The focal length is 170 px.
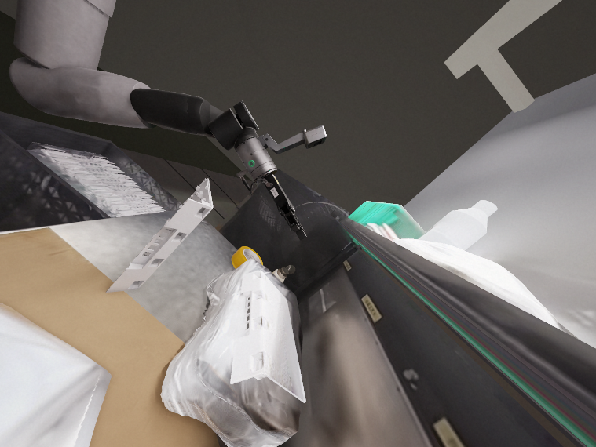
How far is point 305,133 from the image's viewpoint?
34.9cm

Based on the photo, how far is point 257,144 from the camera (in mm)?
350

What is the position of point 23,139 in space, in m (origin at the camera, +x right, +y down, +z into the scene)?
(-0.983, -0.297, 0.600)

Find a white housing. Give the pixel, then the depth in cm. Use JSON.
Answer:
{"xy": [269, 348], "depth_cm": 28.0}

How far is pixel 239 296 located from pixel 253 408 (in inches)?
6.95

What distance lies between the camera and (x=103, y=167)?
782 millimetres

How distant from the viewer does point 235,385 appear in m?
0.252

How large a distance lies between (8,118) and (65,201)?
32.8 centimetres

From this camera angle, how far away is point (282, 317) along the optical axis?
1.291 feet

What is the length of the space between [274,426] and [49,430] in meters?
0.243

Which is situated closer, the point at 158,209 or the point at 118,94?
the point at 118,94

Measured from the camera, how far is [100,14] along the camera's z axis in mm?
286

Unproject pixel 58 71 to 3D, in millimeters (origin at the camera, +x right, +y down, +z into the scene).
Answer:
(-404, -253, 283)

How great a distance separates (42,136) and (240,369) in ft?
3.596

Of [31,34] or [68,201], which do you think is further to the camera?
[68,201]

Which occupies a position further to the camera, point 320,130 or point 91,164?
point 91,164

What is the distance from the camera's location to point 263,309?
0.332m

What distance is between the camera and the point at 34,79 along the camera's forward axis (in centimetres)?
28.0
